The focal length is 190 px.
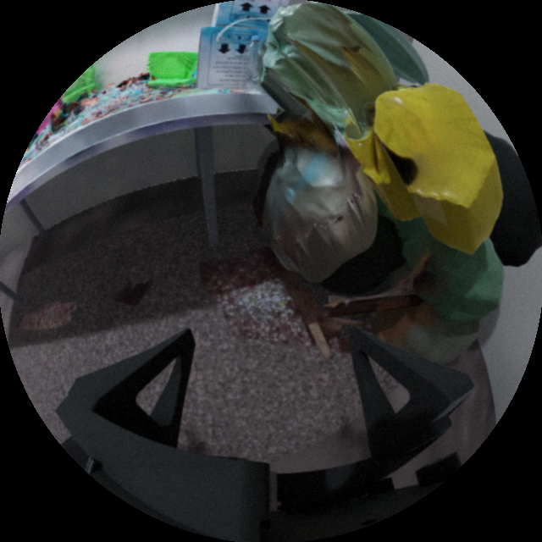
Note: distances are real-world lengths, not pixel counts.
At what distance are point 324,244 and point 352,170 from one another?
18.6 cm

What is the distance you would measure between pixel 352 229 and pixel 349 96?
30.5 cm

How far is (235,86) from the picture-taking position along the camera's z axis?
398mm

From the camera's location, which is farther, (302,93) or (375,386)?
(302,93)

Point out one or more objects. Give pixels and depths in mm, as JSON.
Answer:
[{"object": "green bag", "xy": [339, 119], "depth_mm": 257}, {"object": "grey plastic bag", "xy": [322, 192], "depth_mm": 366}, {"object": "green sack", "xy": [327, 65], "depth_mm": 190}, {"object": "yellow plastic bag", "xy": [406, 155], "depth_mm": 194}]

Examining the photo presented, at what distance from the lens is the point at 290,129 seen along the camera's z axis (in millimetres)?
364

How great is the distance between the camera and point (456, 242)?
0.21m

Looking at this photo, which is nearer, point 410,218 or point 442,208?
point 442,208

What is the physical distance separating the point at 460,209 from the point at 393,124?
157 millimetres

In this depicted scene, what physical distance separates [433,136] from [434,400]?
312 mm

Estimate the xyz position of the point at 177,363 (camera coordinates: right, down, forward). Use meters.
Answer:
(-0.054, 0.053, 0.090)

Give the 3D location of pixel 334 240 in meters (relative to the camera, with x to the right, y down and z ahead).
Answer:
(0.149, -0.070, 0.419)

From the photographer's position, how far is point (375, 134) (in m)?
0.21

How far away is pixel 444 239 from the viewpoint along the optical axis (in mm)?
232

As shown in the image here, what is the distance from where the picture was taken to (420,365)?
0.05 m

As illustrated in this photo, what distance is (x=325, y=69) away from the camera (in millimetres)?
199

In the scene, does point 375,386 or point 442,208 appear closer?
point 375,386

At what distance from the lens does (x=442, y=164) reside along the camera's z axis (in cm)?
15.4
